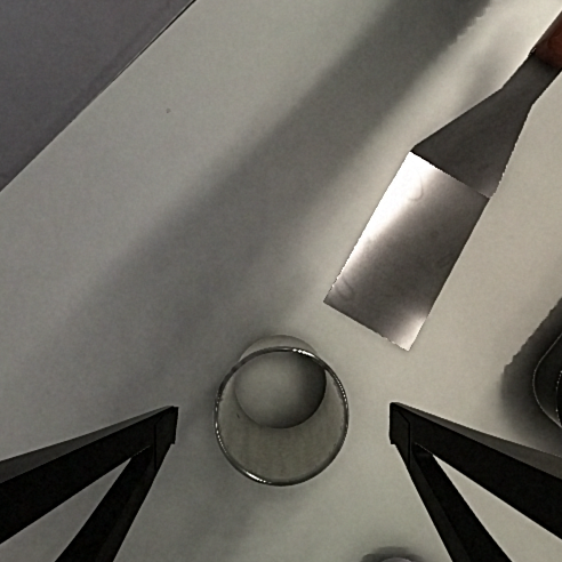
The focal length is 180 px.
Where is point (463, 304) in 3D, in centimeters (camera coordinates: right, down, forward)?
(13.3, 1.7, 13.2)

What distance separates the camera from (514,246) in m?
0.135

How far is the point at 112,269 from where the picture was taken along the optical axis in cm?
13.1

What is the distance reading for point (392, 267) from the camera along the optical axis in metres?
0.131

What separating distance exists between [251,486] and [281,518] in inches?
1.17

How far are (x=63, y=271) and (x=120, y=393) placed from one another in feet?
0.310

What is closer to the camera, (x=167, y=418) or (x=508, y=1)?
(x=167, y=418)

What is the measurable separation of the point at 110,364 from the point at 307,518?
17.3 centimetres

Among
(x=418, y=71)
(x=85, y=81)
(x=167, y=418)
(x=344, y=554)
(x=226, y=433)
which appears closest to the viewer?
(x=167, y=418)

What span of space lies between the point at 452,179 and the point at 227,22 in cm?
20.5

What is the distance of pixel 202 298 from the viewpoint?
0.426ft

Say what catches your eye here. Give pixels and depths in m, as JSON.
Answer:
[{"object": "round container", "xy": [254, 450], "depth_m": 0.103}, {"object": "metal scraper", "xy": [443, 221], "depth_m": 0.134}]

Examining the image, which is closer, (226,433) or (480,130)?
(226,433)

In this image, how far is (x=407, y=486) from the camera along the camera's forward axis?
0.405 ft

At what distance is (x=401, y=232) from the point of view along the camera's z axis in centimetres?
13.3

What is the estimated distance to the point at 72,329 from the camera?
5.03 inches

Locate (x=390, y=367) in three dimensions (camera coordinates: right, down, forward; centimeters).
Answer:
(7.8, 6.2, 12.8)

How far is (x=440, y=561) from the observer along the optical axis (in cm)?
12.0
